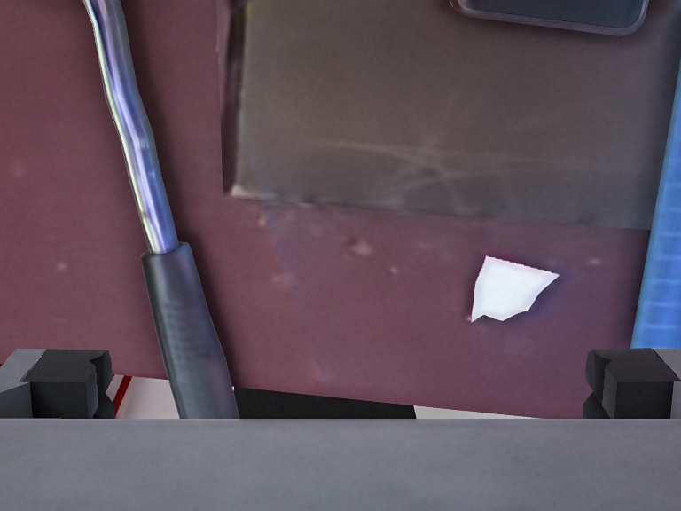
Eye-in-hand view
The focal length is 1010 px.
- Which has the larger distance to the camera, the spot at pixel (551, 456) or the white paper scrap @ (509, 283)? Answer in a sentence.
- Of the spot at pixel (551, 456) and the white paper scrap @ (509, 283), the camera is farther from the white paper scrap @ (509, 283).
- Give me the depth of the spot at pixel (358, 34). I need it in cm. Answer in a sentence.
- The z-distance from the camera to the spot at pixel (358, 34) is 38.7 centimetres.
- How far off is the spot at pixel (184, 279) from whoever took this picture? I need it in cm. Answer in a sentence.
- The range from the camera to the spot at pixel (184, 279) is 39.8 centimetres.
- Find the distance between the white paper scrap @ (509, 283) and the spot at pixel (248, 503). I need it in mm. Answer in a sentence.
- A straight line from the white paper scrap @ (509, 283) to the spot at pixel (248, 503) would be 329 millimetres long.
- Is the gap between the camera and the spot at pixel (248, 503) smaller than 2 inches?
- Nope
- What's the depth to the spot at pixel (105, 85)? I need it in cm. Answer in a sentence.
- The spot at pixel (105, 85) has a depth from the camera of 37.6 centimetres.
